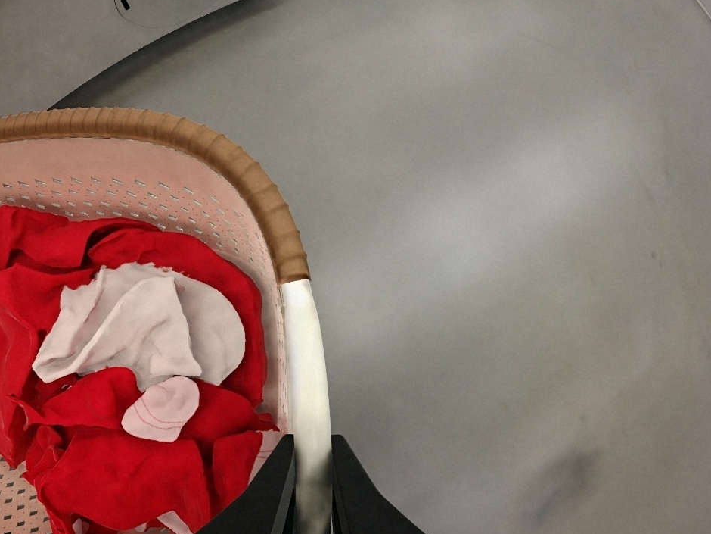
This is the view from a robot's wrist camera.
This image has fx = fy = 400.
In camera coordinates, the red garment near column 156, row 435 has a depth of 164 millimetres.
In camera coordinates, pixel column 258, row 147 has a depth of 329 millimetres.
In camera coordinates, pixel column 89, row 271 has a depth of 190 millimetres.
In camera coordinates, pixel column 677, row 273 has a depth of 357 millimetres.
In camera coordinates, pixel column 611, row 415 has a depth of 322 millimetres.
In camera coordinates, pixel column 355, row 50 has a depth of 355 millimetres.
